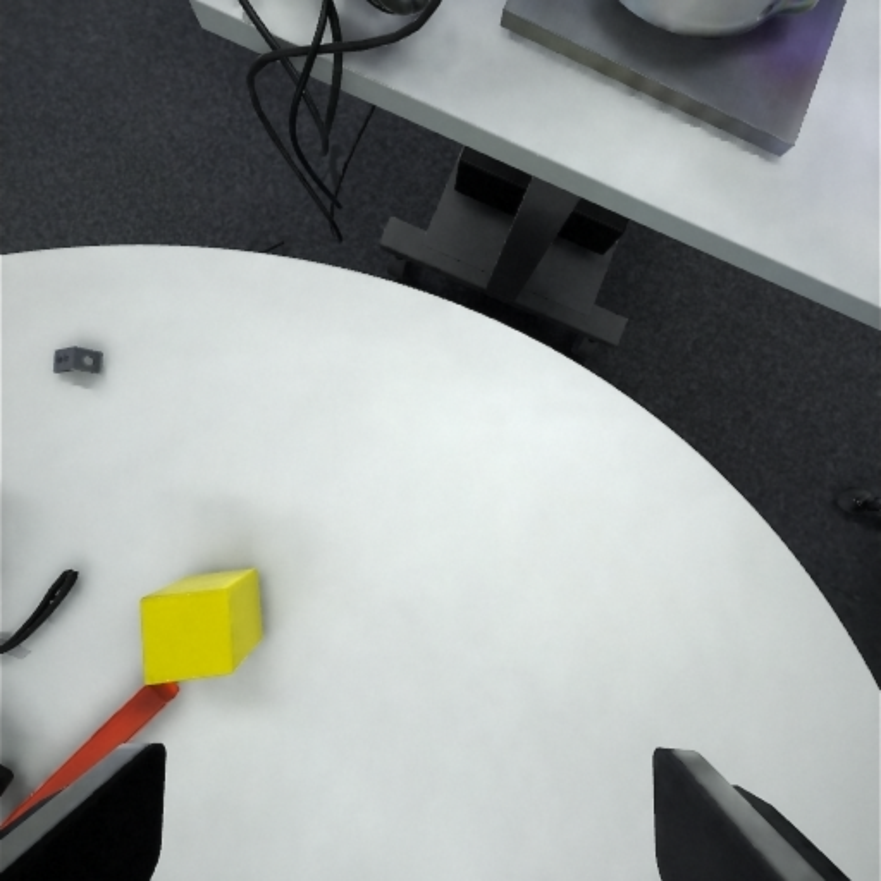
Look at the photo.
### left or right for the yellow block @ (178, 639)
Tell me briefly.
Hmm, left.

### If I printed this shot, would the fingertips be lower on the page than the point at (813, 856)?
No.

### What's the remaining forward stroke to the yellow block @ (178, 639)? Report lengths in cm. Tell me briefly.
Something like 15.7 cm.

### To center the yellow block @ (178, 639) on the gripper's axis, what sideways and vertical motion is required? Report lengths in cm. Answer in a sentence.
The alignment correction needed for the yellow block @ (178, 639) in the gripper frame is 14.6 cm left and 3.4 cm down.

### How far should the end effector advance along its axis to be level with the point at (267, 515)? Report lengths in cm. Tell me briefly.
Around 20.6 cm forward.

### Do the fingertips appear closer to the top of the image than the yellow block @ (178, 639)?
No.

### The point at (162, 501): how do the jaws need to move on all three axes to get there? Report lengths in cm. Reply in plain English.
19.0 cm left, 4.3 cm up and 20.1 cm forward in the gripper frame.

